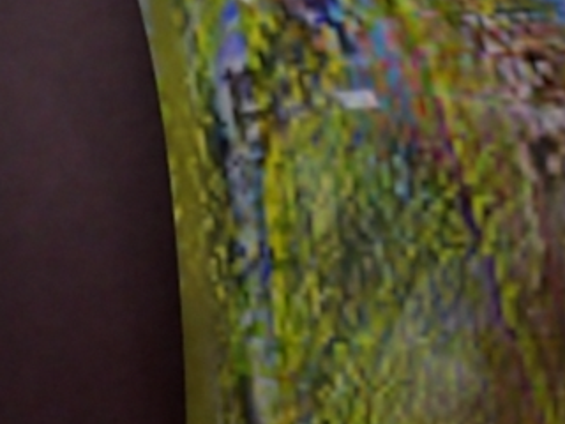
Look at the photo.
Input: At what distance from the camera does the point at (433, 209) appear?
A. 2.6 cm
B. 1.4 cm
C. 4.9 cm
D. 9.1 cm
Output: D
Input: Can you tell how far the point at (461, 334) is from the camera?
A. 9.2 cm
B. 4.9 cm
Output: A
Input: The point at (484, 20) is how far from the camera?
A. 19.9 cm
B. 9.6 cm
Output: B
